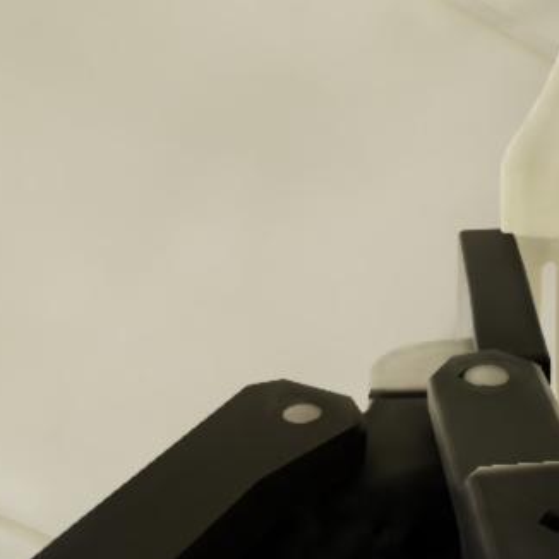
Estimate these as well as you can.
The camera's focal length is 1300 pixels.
What distance is the point at (246, 412) from the camera at? Reply in plain English.
Answer: Looks like 0.121 m.
Tell me the distance from the viewpoint to the point at (311, 230). Reply in plain English.
Answer: 0.249 m from the camera.
Estimate how far from the lens the point at (52, 199) is. Reply in plain English.
Answer: About 0.252 m from the camera.
